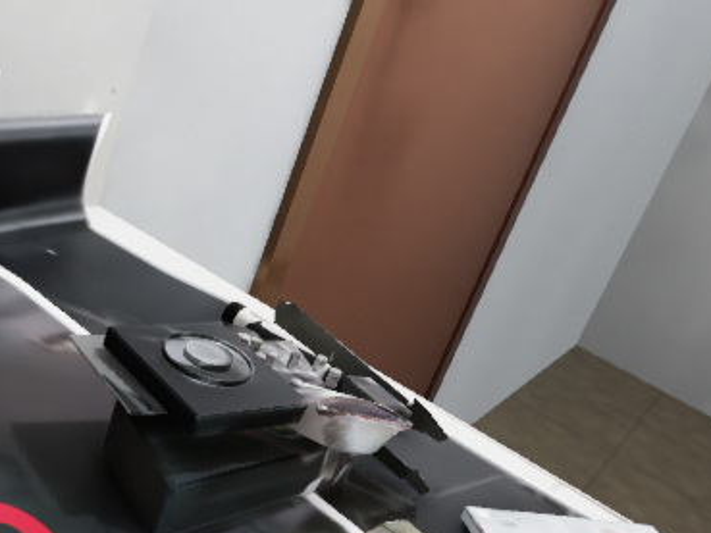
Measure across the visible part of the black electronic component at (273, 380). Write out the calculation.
Physical size ≈ 16.7 cm
Opposite edges: (111, 326), (447, 438)
Size in pixels = sqrt((447 - 111)^2 + (438 - 326)^2) = 354 px
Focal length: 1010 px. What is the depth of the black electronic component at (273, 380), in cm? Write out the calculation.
Depth = focal length * physical size / size in pixels = 1010 * 16.7 / 354 = 47.6 cm
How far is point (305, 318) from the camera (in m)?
0.534
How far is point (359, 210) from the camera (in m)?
1.167
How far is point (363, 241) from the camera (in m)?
1.224
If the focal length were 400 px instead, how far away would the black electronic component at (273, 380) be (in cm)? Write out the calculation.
Depth = focal length * physical size / size in pixels = 400 * 16.7 / 354 = 18.9 cm
